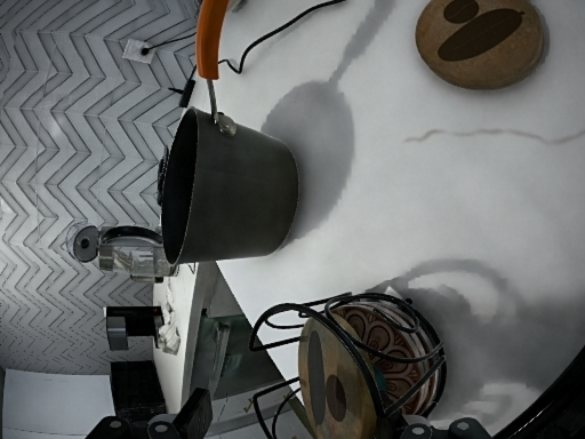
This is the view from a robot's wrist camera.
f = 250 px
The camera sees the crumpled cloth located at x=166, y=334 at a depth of 26.8 in.
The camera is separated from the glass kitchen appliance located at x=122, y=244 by 21.9 in.
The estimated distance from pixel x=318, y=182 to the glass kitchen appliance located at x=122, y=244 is 22.7 in.
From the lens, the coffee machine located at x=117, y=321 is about 30.3 in away.
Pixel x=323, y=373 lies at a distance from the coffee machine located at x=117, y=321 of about 39.4 in.
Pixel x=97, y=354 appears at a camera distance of 45.2 in.
